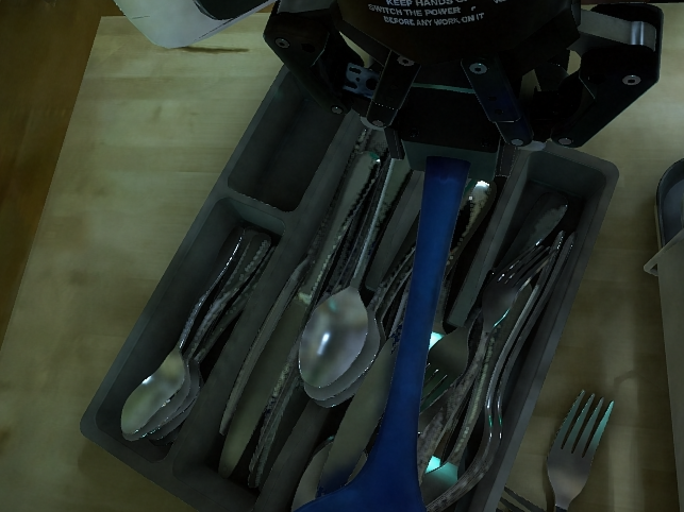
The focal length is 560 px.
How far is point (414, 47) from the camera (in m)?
0.156
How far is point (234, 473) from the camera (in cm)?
38.5
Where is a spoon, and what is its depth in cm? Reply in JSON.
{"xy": [322, 333], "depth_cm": 38.5}
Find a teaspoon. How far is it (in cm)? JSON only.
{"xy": [134, 410], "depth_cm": 36.2}
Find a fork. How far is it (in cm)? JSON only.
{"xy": [491, 308], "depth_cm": 36.5}
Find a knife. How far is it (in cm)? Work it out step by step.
Position in the image: (247, 405)
Opposite edges: (218, 473), (372, 151)
Size in pixels = √((372 - 218)² + (473 - 151)²) = 357 px
Actual size ≈ 25.0 cm
Depth = focal length × actual size / size in pixels = 560 × 25.0 / 357 = 39.2 cm
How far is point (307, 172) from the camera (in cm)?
45.2
